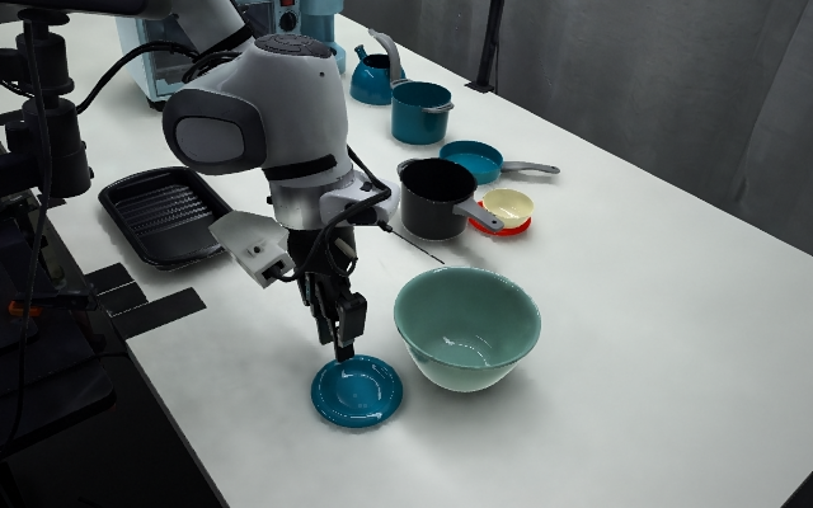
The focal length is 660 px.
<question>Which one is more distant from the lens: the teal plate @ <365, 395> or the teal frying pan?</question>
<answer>The teal frying pan.</answer>
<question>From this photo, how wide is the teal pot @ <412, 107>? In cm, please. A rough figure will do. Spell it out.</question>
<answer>Eleven centimetres.</answer>
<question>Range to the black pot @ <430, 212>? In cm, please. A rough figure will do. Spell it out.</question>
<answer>Ninety-six centimetres.</answer>
